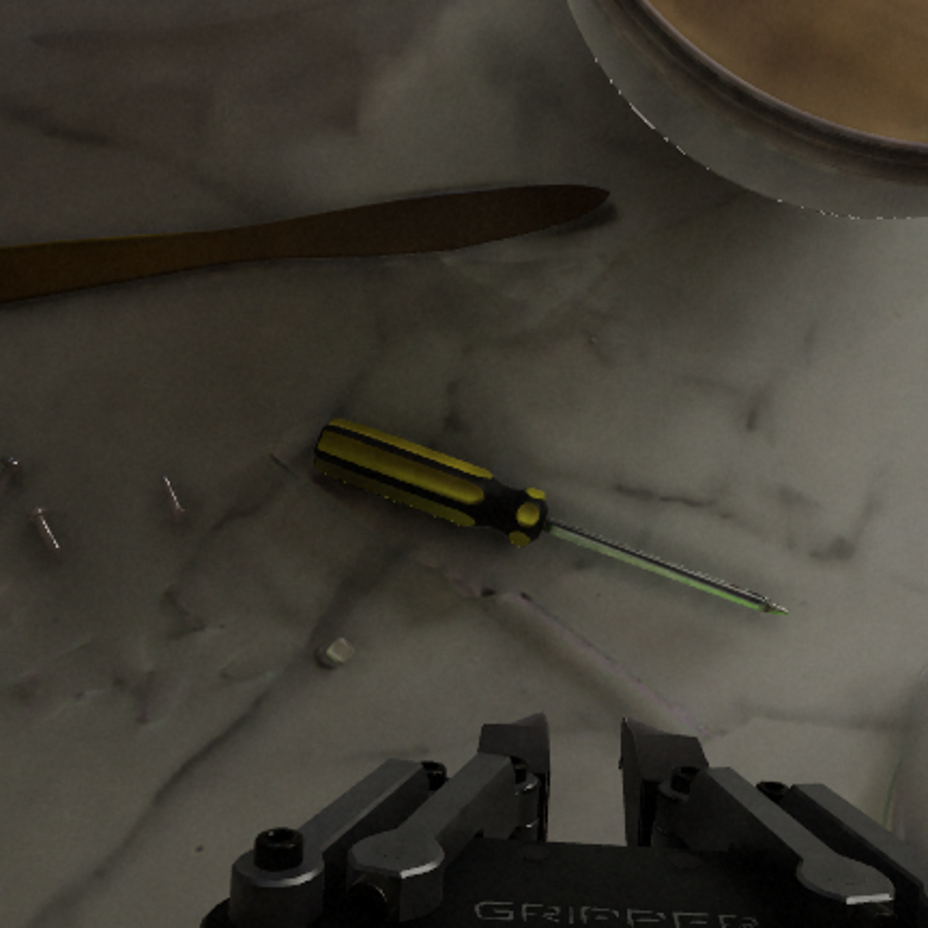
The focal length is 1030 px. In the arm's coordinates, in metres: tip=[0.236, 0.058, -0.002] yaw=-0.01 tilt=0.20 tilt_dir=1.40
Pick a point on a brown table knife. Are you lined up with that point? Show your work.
Brown table knife: pixel (329, 228)
Spot straight below the gripper: (562, 692)
Error right in the image ≈ -0.079 m
Error up in the image ≈ 0.136 m
Image right, in the arm's axes = (cos(yaw), sin(yaw)) = (cos(-0.01), sin(-0.01)) = (1.000, -0.010)
Image up, in the arm's axes = (-sin(yaw), cos(yaw)) = (0.010, 1.000)
Move = error right × image right + error up × image up = -0.079 × (1.000, -0.010) + 0.136 × (0.010, 1.000) = (-0.078, 0.137) m
Goal = tip + move = (0.236, 0.058) + (-0.078, 0.137) = (0.158, 0.195) m
Length of the move = √((-0.078)² + 0.137²) = 0.158 m
Lined up (within 0.02 m)? 0.158 ≥ 0.02, so no
